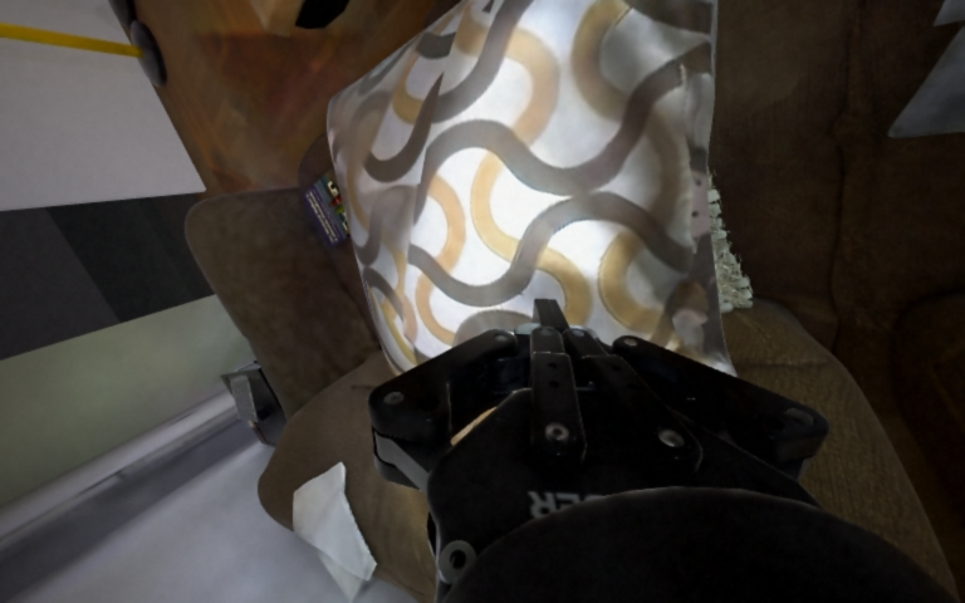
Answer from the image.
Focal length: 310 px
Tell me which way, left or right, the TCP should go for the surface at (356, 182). left
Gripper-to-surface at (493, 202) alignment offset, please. left 2.8 cm / up 4.8 cm
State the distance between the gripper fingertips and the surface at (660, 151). ~16.0 cm
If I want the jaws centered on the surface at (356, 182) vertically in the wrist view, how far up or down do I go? up 6.2 cm
